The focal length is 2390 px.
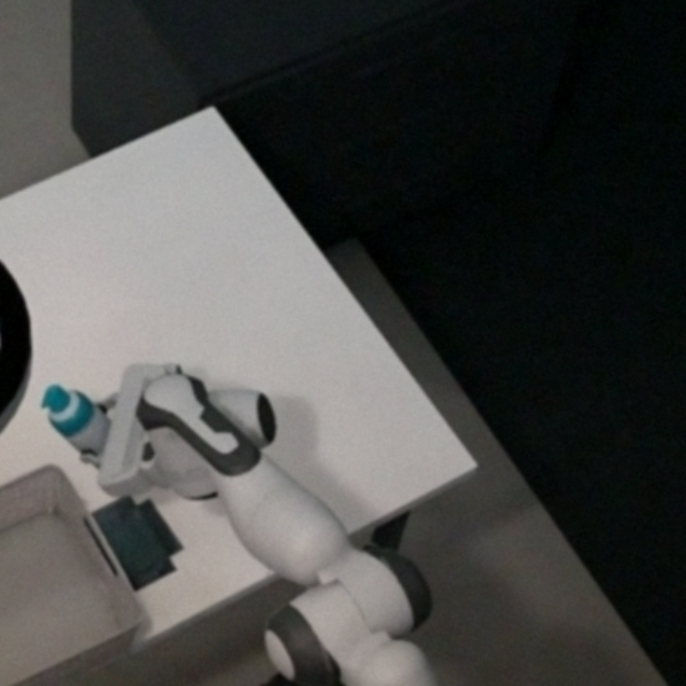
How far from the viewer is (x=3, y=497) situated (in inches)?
138.36

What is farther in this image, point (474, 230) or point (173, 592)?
point (474, 230)

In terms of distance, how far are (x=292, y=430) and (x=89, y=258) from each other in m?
0.451

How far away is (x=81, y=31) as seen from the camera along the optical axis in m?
4.578

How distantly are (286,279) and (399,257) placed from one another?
0.985 meters

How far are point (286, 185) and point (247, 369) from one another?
0.796 m

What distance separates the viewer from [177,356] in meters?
3.778

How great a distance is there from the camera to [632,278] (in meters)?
4.862

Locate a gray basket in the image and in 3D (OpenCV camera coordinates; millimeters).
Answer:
(21, 608), at (-474, 392, 3513)

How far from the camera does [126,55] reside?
4398 mm

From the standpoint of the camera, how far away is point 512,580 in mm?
4473

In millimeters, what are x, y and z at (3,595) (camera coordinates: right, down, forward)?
(-502, 373, 3522)

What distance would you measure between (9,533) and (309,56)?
1.108 meters

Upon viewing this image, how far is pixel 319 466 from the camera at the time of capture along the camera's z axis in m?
3.694

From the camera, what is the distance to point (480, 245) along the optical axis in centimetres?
487.1

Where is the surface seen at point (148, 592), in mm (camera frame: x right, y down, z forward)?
(-290, 372, 3552)

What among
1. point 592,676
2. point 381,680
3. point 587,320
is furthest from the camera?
point 587,320

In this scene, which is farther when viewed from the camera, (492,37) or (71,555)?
(492,37)
